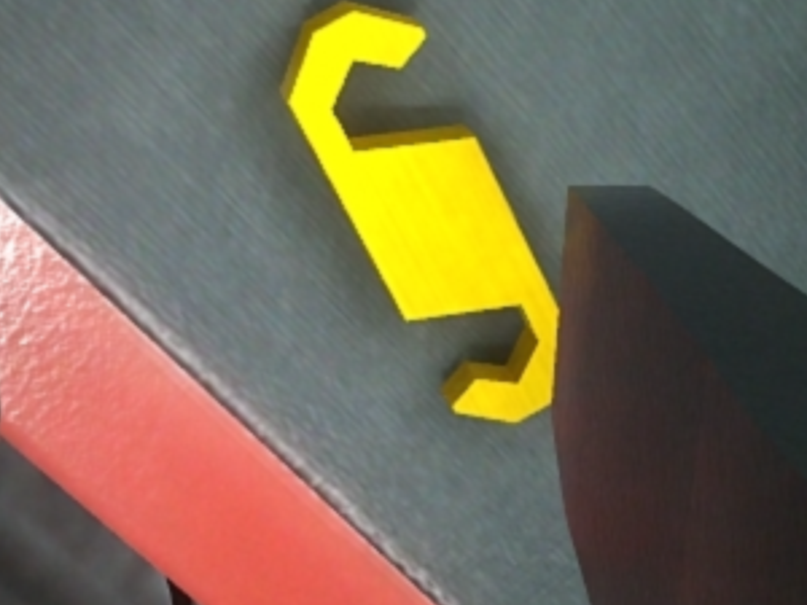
How far are the gripper fingertips from the link at [450, 243]?
133 mm
How far across, left or right, is the point at [318, 498] from the jaws?
Right: 2 mm
Could you estimate how far the point at [318, 498] is from the camera?
273 mm
L/R offset to the point at [606, 98] from the tips?
Right: 51 mm
60 mm forward along the gripper axis — would that still leave it short of the point at [606, 98]? True or false?
True
